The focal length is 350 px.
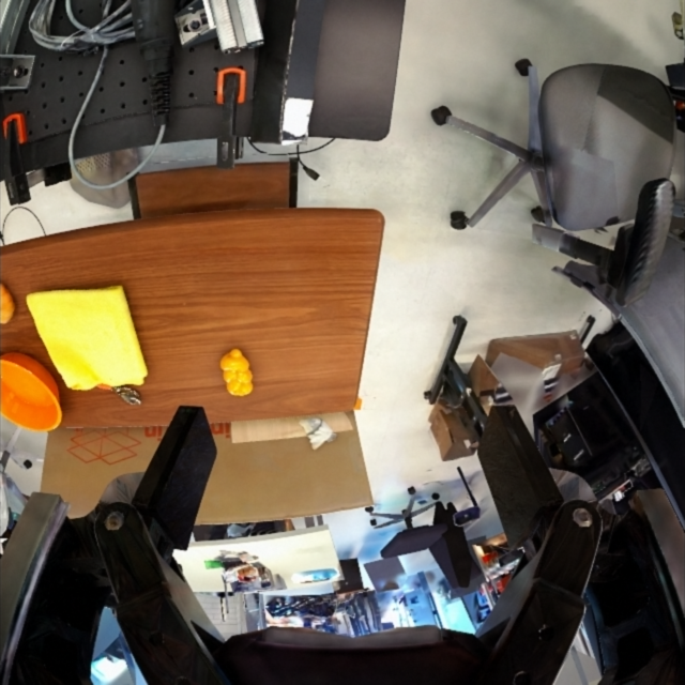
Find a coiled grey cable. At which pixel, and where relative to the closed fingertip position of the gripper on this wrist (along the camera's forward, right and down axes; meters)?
(85, 44), offset (0.065, -0.247, -0.304)

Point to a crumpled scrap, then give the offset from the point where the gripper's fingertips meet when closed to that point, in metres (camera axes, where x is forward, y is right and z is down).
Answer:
[318,428], offset (0.468, -0.042, 0.127)

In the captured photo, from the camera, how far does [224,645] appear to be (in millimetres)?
42

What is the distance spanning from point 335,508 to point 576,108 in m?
0.941

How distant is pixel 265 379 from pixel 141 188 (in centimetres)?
80.3

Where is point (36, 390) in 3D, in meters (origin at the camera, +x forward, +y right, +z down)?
(0.416, -0.504, 0.079)

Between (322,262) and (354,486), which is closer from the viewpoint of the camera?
(322,262)

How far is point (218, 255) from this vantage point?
0.372m

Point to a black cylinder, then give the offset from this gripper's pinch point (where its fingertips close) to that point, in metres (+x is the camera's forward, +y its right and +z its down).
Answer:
(154, 27), offset (0.071, -0.166, -0.296)

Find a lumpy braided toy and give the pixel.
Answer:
[237,363]

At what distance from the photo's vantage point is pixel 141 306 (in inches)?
15.19

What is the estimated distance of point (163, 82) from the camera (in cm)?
23.6

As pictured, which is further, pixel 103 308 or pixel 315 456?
pixel 315 456

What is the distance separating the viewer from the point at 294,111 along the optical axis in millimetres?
307

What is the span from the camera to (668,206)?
36.4 centimetres

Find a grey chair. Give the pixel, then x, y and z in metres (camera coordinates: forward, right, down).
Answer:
(592, 160), at (0.605, 0.599, -0.438)

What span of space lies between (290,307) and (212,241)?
0.131 m

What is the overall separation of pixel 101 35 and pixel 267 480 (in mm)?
621

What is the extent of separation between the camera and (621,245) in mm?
477

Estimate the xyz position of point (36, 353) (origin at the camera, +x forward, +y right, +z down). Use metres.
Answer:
(0.380, -0.456, 0.017)

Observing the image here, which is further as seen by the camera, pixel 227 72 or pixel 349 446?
pixel 349 446

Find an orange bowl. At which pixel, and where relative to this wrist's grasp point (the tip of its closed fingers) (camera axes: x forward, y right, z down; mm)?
(29, 387), offset (297, -519, 55)

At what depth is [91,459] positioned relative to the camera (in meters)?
0.476
